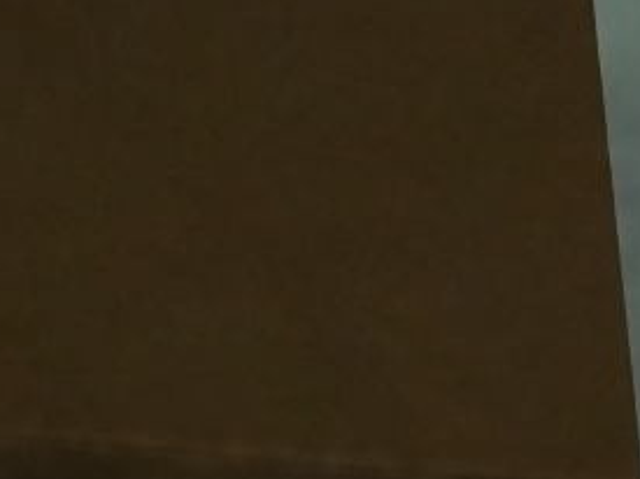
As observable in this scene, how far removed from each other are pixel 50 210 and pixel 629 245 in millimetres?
136

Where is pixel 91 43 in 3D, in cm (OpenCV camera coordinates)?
(-2.5, -2.1, 10.0)

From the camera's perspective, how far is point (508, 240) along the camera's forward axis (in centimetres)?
8.1

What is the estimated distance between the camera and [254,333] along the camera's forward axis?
0.075 metres

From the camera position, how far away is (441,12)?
103 millimetres

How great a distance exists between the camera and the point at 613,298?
7.7cm

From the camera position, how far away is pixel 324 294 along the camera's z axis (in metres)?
0.077

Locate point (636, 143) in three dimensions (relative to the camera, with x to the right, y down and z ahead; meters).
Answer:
(0.074, -0.022, 0.205)

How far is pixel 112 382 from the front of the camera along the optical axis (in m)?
0.072

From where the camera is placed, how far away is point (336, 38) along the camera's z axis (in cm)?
10.0

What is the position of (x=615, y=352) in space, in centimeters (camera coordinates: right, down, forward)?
(2.5, 1.0, 7.3)

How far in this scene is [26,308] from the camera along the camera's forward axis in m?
0.077

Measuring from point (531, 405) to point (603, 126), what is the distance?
35 mm

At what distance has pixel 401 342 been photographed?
74 mm
